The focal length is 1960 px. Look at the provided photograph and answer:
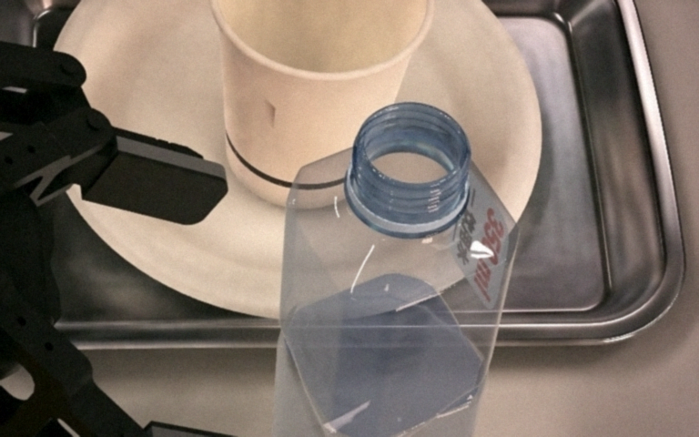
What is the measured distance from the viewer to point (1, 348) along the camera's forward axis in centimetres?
47.6

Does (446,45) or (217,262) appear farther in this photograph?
(446,45)

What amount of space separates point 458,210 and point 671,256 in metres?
0.196

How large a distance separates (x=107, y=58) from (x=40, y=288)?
9.20 inches

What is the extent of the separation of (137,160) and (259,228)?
0.494 feet

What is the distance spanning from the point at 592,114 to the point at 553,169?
1.18 inches

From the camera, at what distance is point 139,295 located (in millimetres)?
676

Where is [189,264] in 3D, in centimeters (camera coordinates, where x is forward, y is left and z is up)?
(66.1, 5.4, -1.6)

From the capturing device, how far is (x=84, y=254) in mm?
685

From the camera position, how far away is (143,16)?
2.390ft

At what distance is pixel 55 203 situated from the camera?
0.697 m

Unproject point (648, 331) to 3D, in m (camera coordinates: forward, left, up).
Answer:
(0.682, -0.104, -0.040)

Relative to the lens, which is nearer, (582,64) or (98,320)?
(98,320)

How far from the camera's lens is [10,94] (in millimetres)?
555

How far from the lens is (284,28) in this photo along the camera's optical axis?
2.283 ft

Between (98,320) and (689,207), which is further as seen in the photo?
(689,207)

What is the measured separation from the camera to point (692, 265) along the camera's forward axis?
27.57 inches
